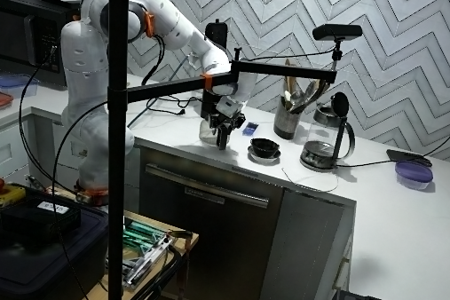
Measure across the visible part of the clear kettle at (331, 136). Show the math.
Physical size ~ 30.4 cm
Endpoints: (322, 169), (344, 93)
Apparent size = sqrt((344 - 322)**2 + (169 - 93)**2) = 79 px
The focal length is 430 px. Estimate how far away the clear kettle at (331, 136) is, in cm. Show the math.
Depth = focal length * physical size / apparent size = 430 * 30.4 / 79 = 165.5 cm
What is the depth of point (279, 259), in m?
1.813
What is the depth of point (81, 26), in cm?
105.8
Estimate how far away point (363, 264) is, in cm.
126.6
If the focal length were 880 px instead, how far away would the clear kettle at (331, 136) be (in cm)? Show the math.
Depth = focal length * physical size / apparent size = 880 * 30.4 / 79 = 338.6 cm
